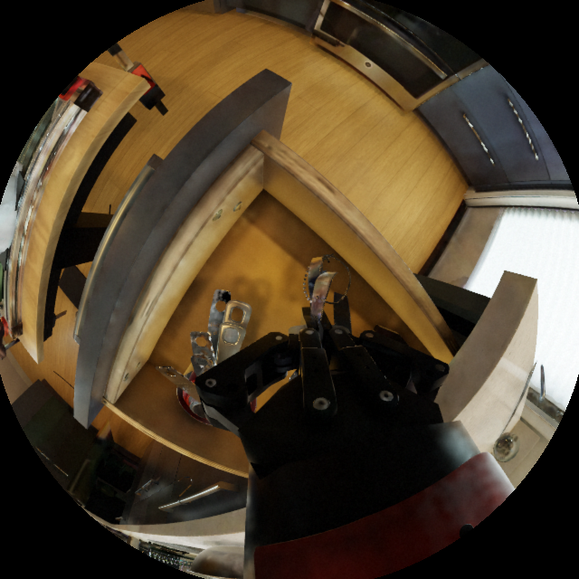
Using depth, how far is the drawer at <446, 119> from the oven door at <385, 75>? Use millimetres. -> The drawer at <446, 119> and the oven door at <385, 75> sit about 418mm from each other.
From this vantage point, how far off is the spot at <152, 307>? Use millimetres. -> The z-distance from the camera to the spot at <152, 307> is 112mm.
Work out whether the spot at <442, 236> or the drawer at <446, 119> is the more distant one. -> Of the two, the spot at <442, 236> and the drawer at <446, 119>, the farther is the spot at <442, 236>.
